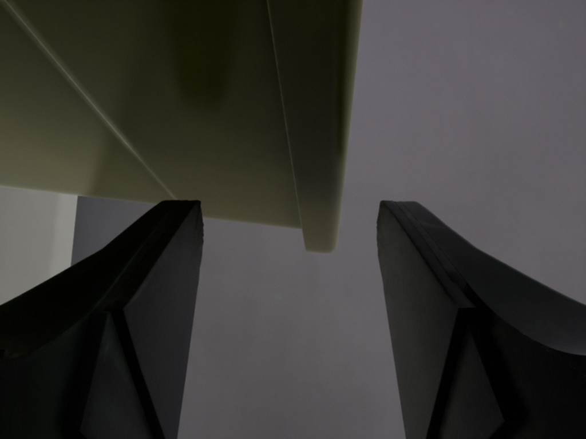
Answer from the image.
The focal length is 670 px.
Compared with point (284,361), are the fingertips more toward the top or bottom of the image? top
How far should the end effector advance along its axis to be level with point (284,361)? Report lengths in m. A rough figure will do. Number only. 0.07
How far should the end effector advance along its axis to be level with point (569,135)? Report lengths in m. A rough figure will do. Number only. 0.20
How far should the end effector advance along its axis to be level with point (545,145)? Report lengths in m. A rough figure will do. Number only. 0.19
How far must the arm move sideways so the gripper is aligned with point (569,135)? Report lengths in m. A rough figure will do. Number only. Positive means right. 0.19
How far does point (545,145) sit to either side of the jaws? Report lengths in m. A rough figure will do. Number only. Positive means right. 0.17
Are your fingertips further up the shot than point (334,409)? yes
